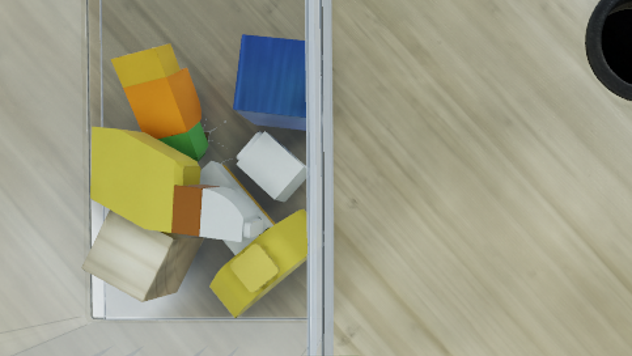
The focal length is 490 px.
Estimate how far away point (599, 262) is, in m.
0.370
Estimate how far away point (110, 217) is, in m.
0.344
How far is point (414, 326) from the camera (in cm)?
38.4
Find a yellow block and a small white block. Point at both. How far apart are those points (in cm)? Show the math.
Yellow block: at (141, 196), depth ≈ 32.7 cm
Small white block: at (267, 157), depth ≈ 35.5 cm
Gap in the image plane ≈ 8.4 cm
Depth gap = 35.5 - 32.7 = 2.8 cm
Straight-line distance = √(gap in the image plane² + depth gap²) = √(8.4² + 2.8²) = 8.9 cm
